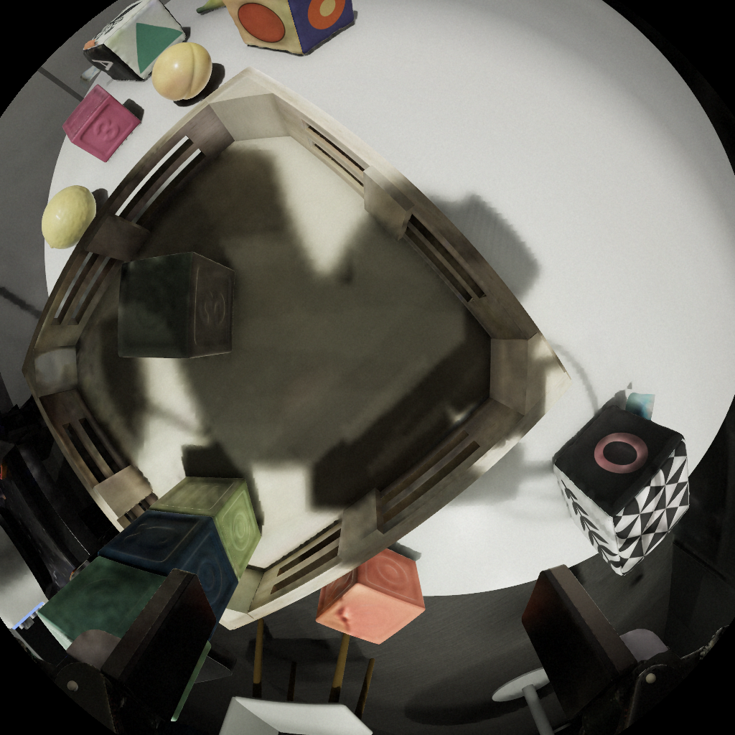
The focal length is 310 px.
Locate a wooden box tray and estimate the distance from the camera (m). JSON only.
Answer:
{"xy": [419, 348], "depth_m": 0.185}

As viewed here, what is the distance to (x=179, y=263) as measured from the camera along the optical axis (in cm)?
12.6

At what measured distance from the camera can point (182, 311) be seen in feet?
0.42

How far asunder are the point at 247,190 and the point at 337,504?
224 mm

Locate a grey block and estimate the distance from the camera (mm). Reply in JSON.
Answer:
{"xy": [187, 296], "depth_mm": 128}

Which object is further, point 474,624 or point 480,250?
point 474,624

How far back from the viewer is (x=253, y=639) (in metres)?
1.04

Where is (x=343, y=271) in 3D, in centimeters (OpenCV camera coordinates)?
(-1.5, -5.8, 18.0)

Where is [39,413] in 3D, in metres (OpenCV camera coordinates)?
(-0.414, 0.058, 0.222)

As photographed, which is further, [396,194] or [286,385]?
[286,385]

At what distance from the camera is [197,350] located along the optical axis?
0.14 meters

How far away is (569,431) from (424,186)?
205mm

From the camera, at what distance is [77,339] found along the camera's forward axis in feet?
0.60

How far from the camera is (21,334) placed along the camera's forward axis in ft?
2.14

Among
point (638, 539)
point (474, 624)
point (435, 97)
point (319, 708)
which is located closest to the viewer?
point (638, 539)

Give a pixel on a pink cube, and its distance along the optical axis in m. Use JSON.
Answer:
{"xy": [104, 143], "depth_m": 0.149}

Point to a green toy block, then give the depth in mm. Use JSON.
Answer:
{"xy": [235, 506], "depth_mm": 172}

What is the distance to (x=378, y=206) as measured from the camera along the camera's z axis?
0.15 m

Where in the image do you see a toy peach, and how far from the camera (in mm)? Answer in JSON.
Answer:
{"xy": [194, 74], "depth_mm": 132}

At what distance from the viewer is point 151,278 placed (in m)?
0.13

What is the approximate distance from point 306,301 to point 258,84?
5.77 inches

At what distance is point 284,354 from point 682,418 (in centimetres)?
38.5
